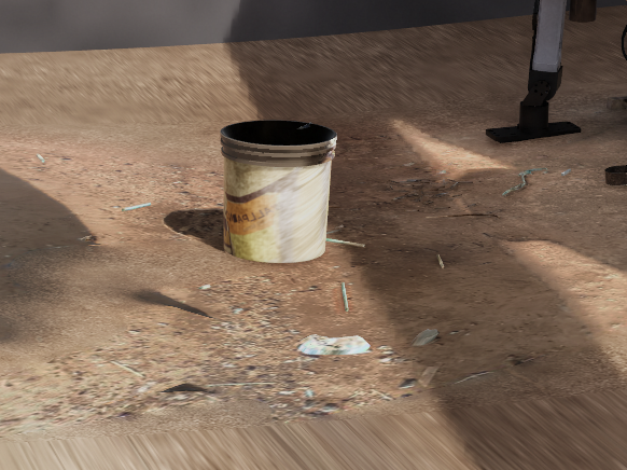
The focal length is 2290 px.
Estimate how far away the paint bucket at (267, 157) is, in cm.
423.1
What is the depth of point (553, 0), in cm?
486.4
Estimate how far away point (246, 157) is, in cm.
417.2
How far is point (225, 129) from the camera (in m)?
4.269
